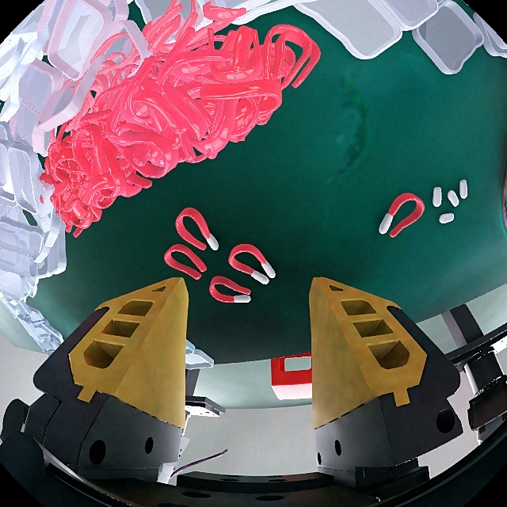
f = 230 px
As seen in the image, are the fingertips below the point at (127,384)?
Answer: No.
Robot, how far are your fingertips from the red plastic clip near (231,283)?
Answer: The red plastic clip near (231,283) is 9.4 cm away.
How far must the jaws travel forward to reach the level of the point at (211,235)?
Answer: Approx. 6.8 cm.
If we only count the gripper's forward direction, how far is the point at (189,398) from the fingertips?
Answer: Looks like 3.2 cm.
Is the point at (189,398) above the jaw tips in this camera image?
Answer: No.
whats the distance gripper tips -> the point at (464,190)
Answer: Approximately 18.0 cm.
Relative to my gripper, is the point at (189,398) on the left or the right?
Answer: Going by the photo, left.
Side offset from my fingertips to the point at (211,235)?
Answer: 2.9 cm to the left, roughly.
